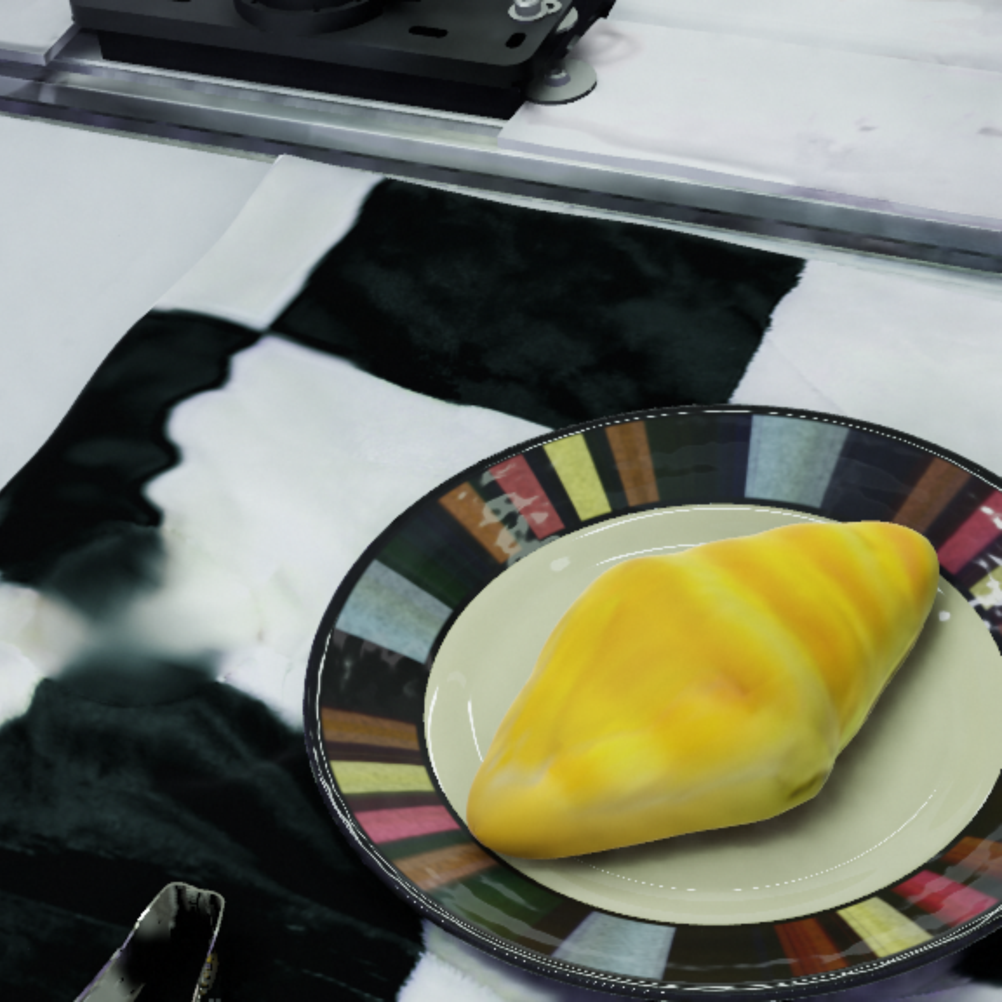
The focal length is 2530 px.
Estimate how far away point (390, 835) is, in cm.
66.3
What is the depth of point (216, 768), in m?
0.713
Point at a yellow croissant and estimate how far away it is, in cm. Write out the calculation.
Pixel: (630, 674)
Opposite edges: (495, 732), (914, 642)
Apparent size = √((914 - 495)² + (732 - 642)²) = 429 px
True size ≈ 12.1 cm
Distance from the camera = focal length · true size / apparent size = 2530 · 12.1 / 429 = 71.4 cm
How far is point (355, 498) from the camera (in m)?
0.784
